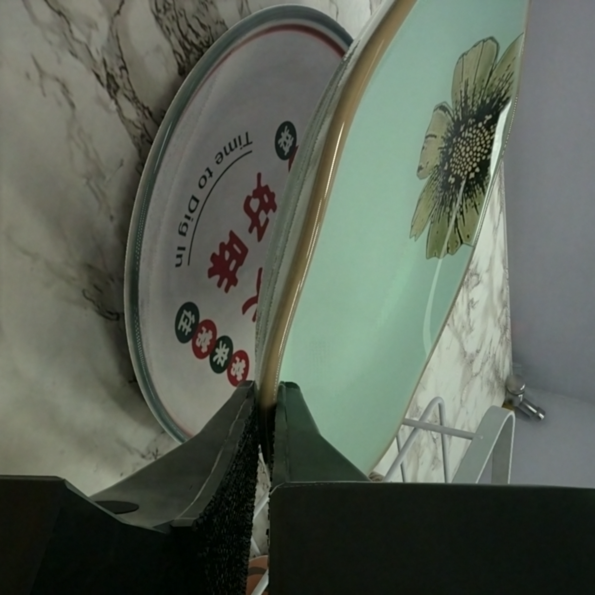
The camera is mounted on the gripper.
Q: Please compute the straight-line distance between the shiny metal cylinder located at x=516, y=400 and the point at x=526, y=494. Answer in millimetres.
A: 886
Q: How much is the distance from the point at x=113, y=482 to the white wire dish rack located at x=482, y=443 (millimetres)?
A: 168
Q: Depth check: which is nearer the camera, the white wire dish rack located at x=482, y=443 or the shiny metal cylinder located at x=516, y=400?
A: white wire dish rack
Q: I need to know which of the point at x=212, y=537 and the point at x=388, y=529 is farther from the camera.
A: point at x=212, y=537
